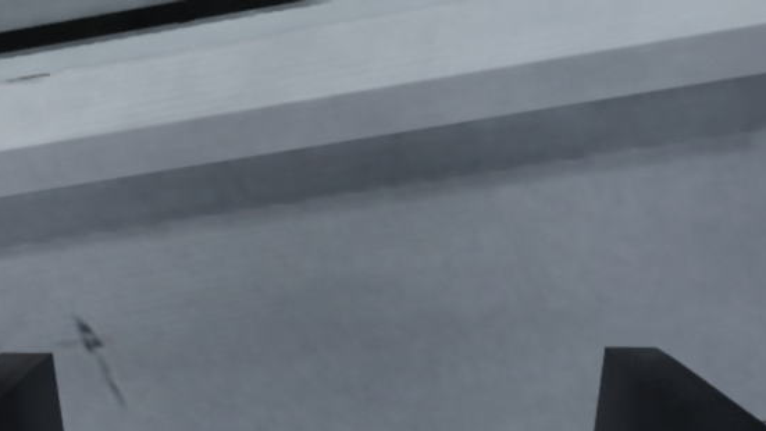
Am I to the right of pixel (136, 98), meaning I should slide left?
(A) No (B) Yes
(B) Yes
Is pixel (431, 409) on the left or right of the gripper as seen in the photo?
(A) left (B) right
(B) right
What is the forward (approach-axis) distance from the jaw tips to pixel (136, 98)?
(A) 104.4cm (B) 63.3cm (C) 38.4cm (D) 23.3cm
(D) 23.3cm
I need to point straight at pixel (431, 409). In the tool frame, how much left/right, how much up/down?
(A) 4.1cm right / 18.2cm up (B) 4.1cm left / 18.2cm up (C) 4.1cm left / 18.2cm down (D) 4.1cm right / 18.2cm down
(D) 4.1cm right / 18.2cm down
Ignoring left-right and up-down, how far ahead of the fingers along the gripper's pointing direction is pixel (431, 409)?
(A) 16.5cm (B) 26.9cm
(B) 26.9cm
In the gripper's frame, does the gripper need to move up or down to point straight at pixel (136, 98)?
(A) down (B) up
(A) down
